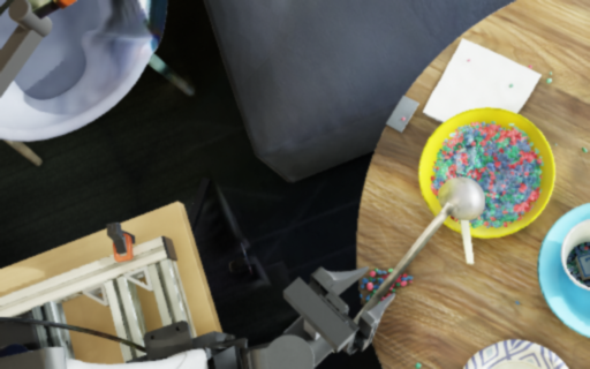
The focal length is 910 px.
The distance from the camera to the white napkin at x=453, y=97 is one hundred twenty-nine centimetres.
In terms of distance to the camera, between the spot at pixel x=311, y=360 and the silver serving spoon at x=467, y=195 the larger belongs to the silver serving spoon at x=467, y=195.
Relative to the spot at pixel x=415, y=104, the spot at pixel x=252, y=14 is further back by eighty-eight centimetres.
